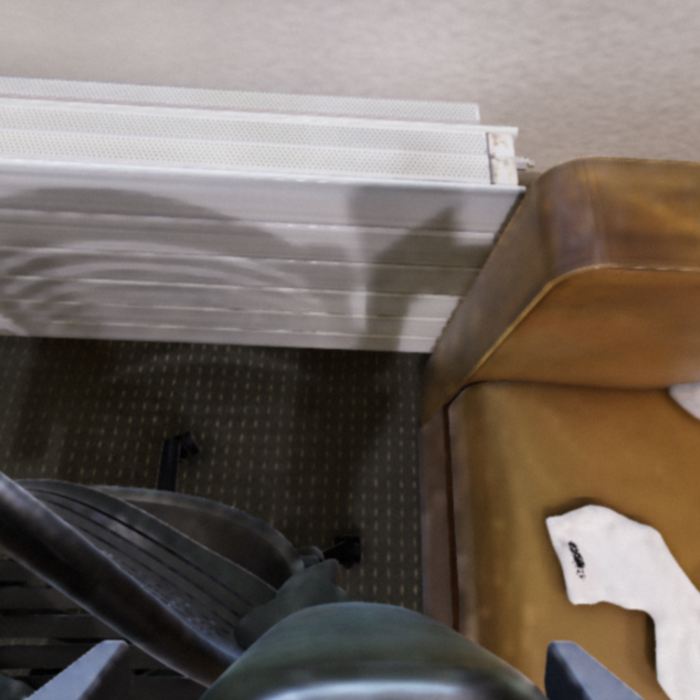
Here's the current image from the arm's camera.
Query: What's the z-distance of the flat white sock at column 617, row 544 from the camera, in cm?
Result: 47.7 cm.
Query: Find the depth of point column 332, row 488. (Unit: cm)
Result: Close to 93.7 cm.
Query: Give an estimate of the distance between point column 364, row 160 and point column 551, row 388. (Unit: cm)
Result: They're about 34.1 cm apart.
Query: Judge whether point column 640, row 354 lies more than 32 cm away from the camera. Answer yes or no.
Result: Yes.
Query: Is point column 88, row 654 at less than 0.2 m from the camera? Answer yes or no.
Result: Yes.
